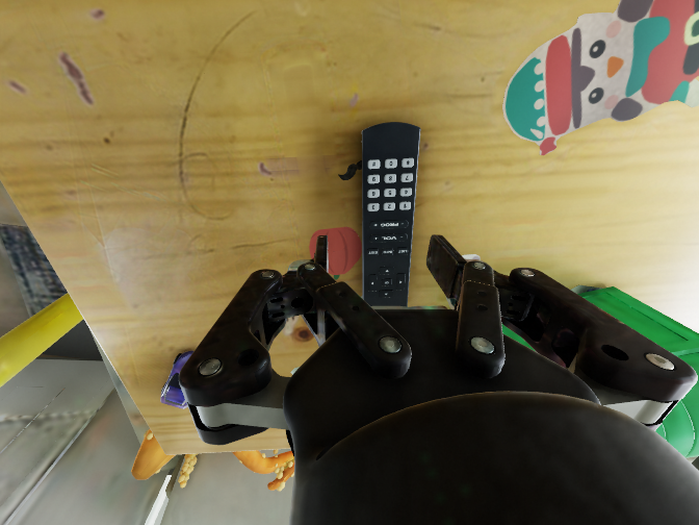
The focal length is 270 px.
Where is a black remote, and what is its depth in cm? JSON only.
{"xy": [394, 146], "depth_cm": 17.1}
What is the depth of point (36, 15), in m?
0.15
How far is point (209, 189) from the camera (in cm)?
19.6
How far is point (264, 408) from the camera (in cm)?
7.2
